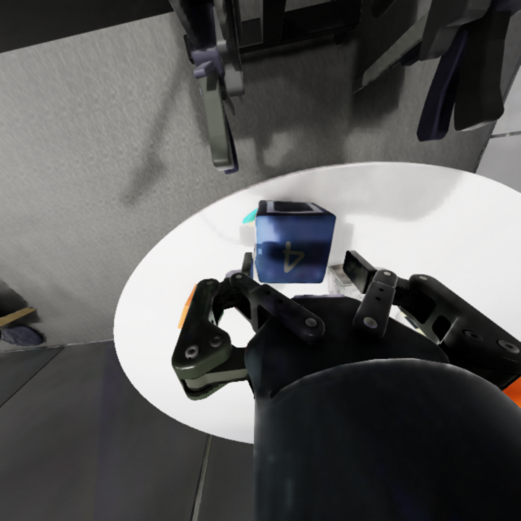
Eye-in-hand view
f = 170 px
<question>How far left or right of the fingertips is the point at 500,214?</question>
<answer>right by 293 millimetres</answer>
<question>Looking at the image, how far left or right of the fingertips is the point at 419,260?</question>
<answer>right by 216 millimetres</answer>
<question>Must the jaws be moved left so they line up with the point at 215,104?</question>
<answer>yes</answer>
